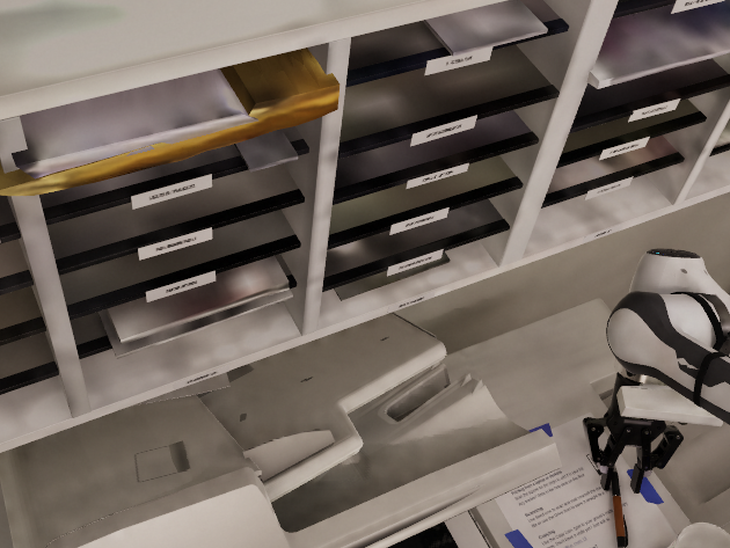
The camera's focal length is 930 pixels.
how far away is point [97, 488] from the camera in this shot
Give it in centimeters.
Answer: 88.8 cm
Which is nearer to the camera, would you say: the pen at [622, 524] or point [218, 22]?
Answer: point [218, 22]
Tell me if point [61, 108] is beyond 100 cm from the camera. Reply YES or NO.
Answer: NO
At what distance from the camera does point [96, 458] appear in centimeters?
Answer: 95.2 cm
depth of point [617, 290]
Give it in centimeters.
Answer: 210.5 cm
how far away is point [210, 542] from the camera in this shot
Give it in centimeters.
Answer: 85.0 cm
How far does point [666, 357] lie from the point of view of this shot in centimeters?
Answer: 107.3 cm
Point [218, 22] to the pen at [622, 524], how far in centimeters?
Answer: 96.5 cm
